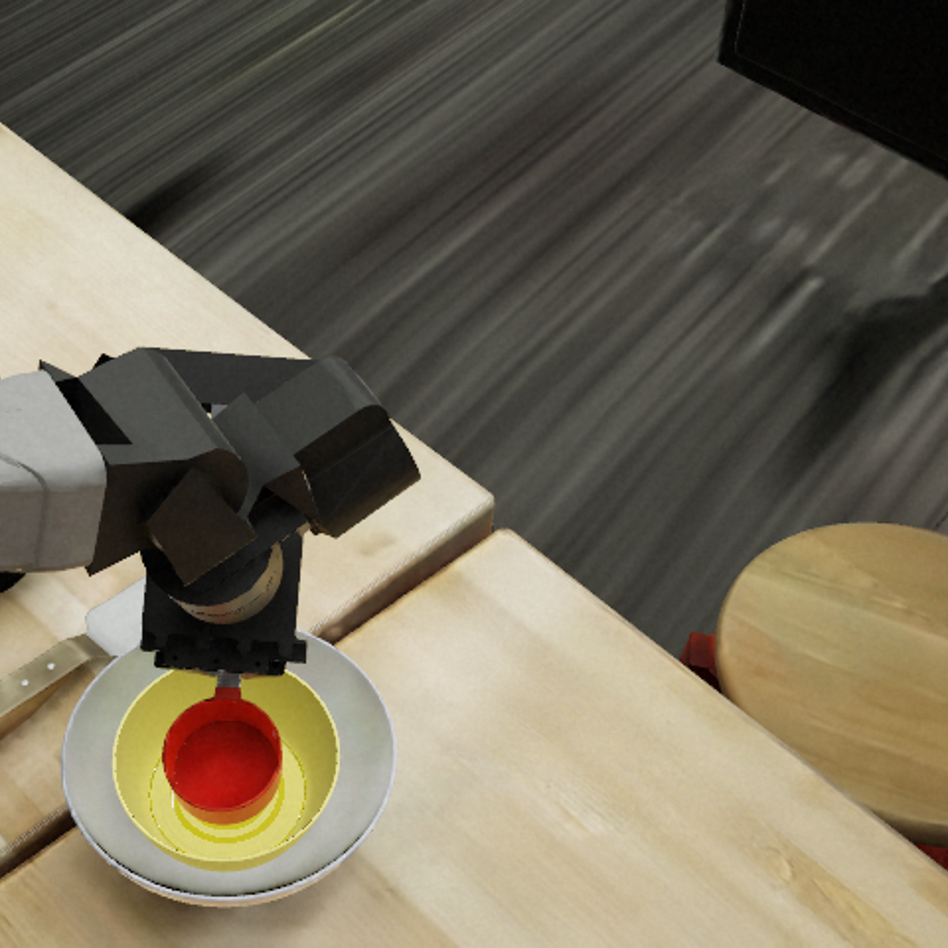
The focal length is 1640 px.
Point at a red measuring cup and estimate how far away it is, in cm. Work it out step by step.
Position in the image: (234, 775)
Opposite edges: (187, 707), (260, 811)
Span in pixels = sqrt((260 - 187)**2 + (811 - 707)**2) = 127 px
True span ~ 6.6 cm
Depth = focal length * true span / span in pixels = 1640 * 6.6 / 127 = 85.2 cm
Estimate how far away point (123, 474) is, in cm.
61.0
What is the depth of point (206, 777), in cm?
87.7
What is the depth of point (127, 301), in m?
1.222
